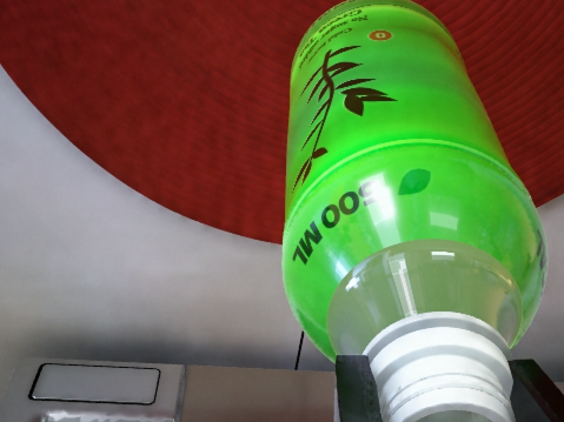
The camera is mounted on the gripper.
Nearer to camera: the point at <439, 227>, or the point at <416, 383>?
The point at <416, 383>.
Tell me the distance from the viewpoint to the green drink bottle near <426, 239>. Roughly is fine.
17 cm.
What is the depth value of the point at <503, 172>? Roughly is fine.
18 cm.
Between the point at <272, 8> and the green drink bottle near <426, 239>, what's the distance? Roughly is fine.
21 cm.
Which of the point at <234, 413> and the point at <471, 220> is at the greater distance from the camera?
The point at <234, 413>.
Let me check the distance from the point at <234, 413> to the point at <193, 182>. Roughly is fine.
12 cm.
